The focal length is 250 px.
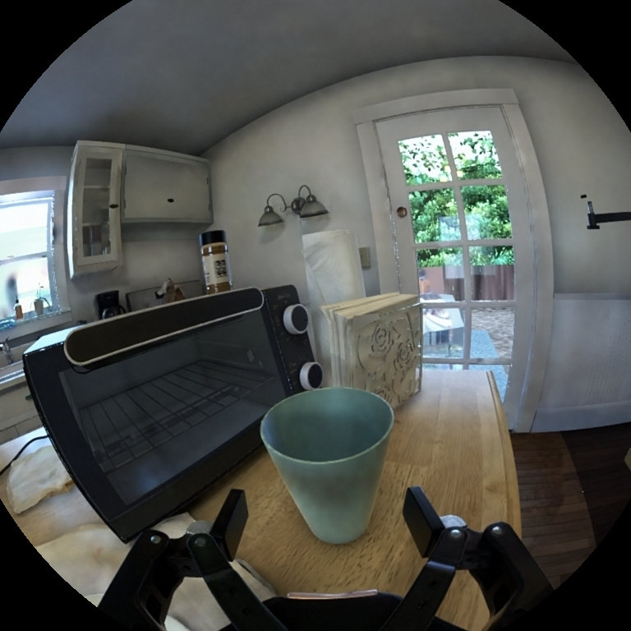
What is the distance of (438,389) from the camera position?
1.287 ft

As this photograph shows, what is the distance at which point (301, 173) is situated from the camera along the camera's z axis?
156.1 cm

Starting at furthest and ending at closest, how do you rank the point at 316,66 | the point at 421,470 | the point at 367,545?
1. the point at 316,66
2. the point at 421,470
3. the point at 367,545

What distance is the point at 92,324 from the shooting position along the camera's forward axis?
0.409ft

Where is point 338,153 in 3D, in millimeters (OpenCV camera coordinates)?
(148, -1060, 1402)

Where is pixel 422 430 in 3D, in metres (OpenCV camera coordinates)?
(0.146, 0.157, 0.296)

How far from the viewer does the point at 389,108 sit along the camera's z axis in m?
1.137

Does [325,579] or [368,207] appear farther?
[368,207]

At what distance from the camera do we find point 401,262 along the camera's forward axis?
1393mm

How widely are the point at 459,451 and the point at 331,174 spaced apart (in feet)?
5.374

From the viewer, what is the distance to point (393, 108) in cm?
112.8

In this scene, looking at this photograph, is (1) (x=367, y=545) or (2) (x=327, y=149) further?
(2) (x=327, y=149)

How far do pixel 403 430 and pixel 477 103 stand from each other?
1714 millimetres

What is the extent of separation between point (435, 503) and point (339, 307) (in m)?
0.250

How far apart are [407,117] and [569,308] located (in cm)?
148.7

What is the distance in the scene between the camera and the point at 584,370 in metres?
0.879

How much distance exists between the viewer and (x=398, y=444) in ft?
0.916
